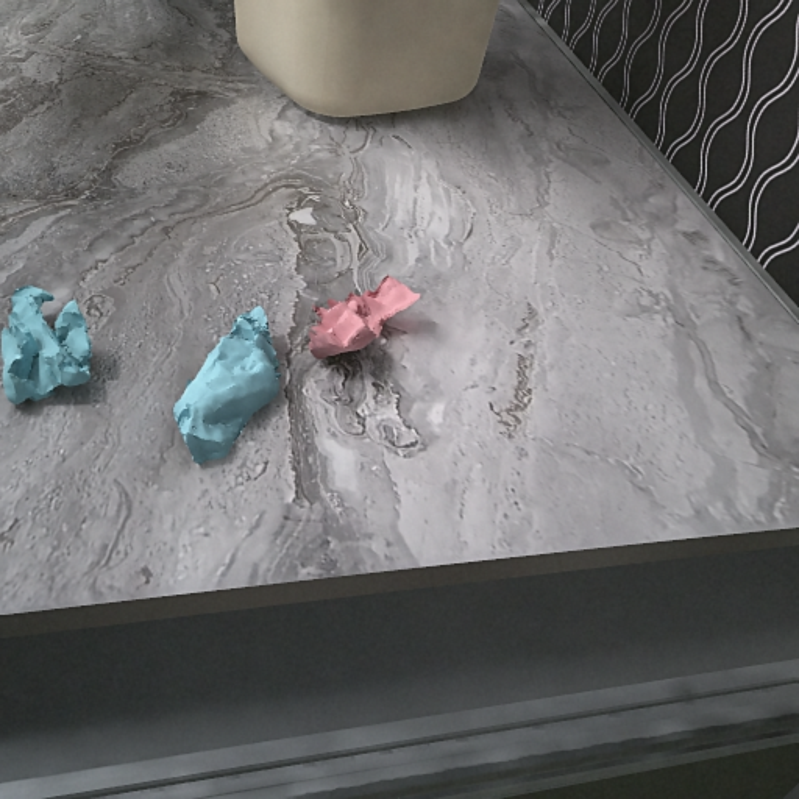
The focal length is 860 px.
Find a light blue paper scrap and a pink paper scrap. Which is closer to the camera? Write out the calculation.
Light blue paper scrap: at (228, 378), depth ≈ 41.9 cm
Pink paper scrap: at (347, 320), depth ≈ 46.6 cm
Depths: 41.9 < 46.6
Answer: light blue paper scrap
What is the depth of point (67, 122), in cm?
62.8
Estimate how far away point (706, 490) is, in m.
0.437
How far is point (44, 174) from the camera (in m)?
0.573
